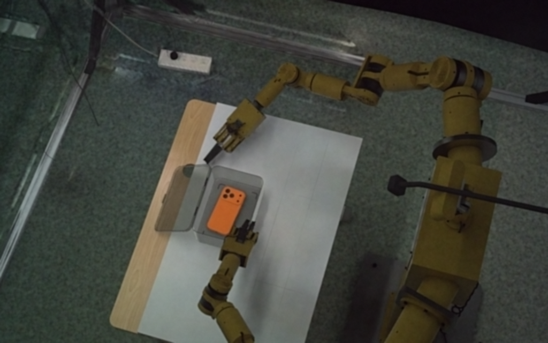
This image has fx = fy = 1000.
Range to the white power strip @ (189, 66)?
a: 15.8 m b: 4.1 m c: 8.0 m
b
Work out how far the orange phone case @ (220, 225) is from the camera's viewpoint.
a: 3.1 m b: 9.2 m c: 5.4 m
a
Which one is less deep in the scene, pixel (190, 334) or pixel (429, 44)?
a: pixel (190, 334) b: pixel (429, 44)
a
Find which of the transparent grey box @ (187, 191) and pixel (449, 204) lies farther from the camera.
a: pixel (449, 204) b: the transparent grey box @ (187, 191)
b
